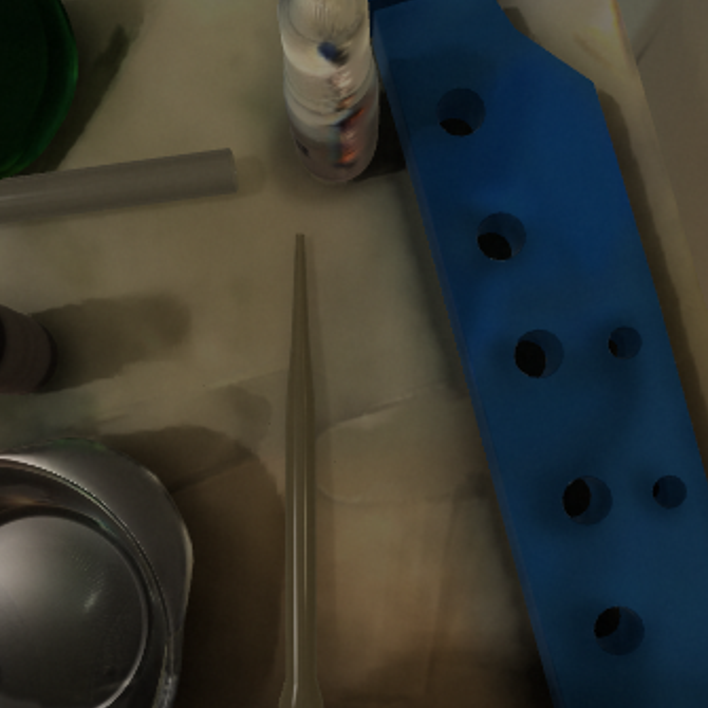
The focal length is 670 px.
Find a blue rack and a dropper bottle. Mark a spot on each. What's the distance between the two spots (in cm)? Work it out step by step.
Blue rack: at (666, 605), depth: about 15.9 cm
Dropper bottle: at (322, 134), depth: about 15.1 cm
Offset across the image: about 13.6 cm
Depth offset = 15.9 - 15.1 = 0.8 cm
Straight-line distance = sqrt(offset across the image^2 + depth offset^2) = sqrt(13.6^2 + 0.8^2) = 13.6 cm
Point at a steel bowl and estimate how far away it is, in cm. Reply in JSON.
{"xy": [64, 561], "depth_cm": 18.4}
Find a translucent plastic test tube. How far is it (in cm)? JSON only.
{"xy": [81, 199], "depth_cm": 17.5}
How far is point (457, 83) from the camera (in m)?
0.162
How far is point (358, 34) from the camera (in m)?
0.123
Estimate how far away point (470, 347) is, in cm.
16.2
